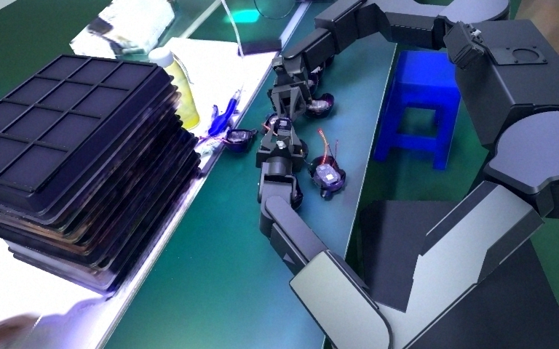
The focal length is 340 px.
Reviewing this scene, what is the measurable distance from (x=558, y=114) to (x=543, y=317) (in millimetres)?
914

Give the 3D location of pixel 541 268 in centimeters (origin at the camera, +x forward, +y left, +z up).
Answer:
(116.0, -90.3, -32.5)

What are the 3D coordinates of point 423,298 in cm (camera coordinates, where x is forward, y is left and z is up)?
(46.3, -19.9, -17.1)

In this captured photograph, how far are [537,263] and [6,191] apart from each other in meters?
1.496

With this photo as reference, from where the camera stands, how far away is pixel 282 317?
64.9 cm

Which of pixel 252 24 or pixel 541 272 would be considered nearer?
pixel 541 272

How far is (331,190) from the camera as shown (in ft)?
2.651

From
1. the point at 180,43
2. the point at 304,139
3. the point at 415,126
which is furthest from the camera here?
the point at 415,126

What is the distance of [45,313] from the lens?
2.275 feet

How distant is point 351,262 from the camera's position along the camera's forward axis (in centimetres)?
150.7

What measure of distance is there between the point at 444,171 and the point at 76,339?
5.675 ft

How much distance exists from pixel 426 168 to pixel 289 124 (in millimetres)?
1297

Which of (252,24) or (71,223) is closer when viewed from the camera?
(71,223)

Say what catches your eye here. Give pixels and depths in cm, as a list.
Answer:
- black tray [60, 148]: 53.4 cm
- black housing [314, 176]: 84.6 cm
- blue stool [423, 72]: 156.0 cm

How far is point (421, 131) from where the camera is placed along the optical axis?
199.3 centimetres

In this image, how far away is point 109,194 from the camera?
2.021 ft

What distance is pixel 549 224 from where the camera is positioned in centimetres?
152.7

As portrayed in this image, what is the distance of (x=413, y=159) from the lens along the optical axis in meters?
1.859
